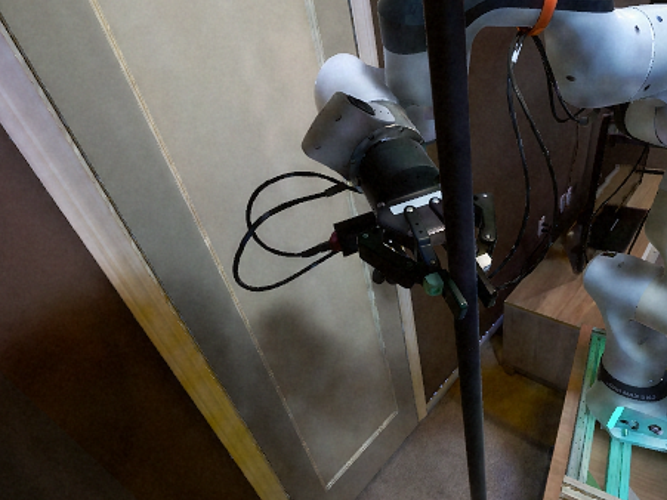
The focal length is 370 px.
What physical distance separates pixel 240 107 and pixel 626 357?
2.957 ft

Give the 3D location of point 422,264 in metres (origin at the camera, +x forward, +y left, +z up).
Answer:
(0.292, -0.075, -0.012)

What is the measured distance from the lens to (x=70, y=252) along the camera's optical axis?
655mm

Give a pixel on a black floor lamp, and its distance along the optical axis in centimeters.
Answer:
(457,181), 23.0 centimeters

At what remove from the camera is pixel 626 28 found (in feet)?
1.222

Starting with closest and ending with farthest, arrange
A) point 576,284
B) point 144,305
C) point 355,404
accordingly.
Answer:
1. point 144,305
2. point 355,404
3. point 576,284

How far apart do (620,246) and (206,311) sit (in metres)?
1.862

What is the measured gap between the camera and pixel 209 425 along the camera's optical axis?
2.964 ft

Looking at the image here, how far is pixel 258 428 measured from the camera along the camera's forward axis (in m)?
1.003

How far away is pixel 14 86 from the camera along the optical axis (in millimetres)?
567

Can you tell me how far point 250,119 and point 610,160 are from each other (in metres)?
1.395

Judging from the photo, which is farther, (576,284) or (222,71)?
(576,284)

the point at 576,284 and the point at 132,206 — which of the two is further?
the point at 576,284

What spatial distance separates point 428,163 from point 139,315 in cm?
62.8

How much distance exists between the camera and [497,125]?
1.419 metres

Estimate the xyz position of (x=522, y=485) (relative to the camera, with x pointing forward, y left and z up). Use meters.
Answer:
(1.283, -0.731, -0.907)

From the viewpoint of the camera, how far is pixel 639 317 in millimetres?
576

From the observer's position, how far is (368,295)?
1.171m
